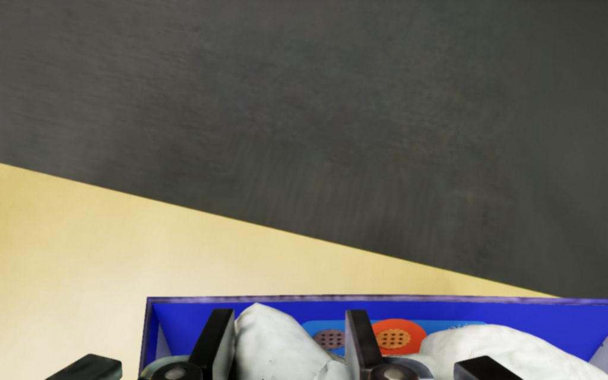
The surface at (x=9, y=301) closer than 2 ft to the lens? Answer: yes
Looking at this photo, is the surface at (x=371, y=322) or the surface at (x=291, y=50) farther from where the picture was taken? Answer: the surface at (x=291, y=50)
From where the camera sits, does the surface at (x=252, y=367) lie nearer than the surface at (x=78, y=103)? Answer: yes
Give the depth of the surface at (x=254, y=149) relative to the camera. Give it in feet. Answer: 4.4 ft
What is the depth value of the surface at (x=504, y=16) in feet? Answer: 5.0 ft
